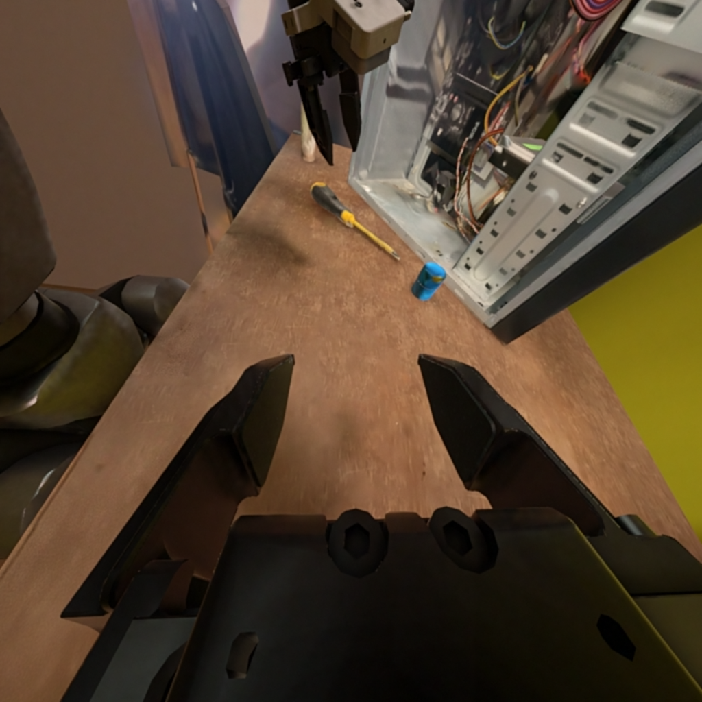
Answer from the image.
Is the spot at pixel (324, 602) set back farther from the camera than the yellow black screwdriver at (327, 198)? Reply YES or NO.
NO.

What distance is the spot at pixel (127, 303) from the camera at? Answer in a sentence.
I'd say 27.4 cm.

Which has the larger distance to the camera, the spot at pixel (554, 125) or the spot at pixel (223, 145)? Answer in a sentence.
The spot at pixel (223, 145) sits farther back.

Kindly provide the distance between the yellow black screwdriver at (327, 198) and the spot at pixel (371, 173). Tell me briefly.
Around 18.1 cm.

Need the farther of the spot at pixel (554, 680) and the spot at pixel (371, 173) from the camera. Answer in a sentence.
The farther one is the spot at pixel (371, 173).

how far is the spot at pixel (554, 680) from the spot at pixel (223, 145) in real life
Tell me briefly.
Looks like 70.1 cm.

